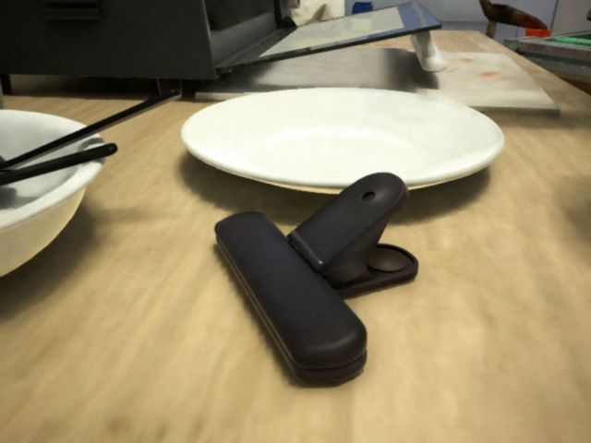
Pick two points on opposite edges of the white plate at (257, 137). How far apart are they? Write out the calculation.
True span ≈ 16.5 cm
Opposite edges: (182, 140), (505, 140)
Span in the image = 505 - 182 = 323 px
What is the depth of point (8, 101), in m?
0.401
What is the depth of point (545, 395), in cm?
12.1
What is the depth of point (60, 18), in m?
0.372
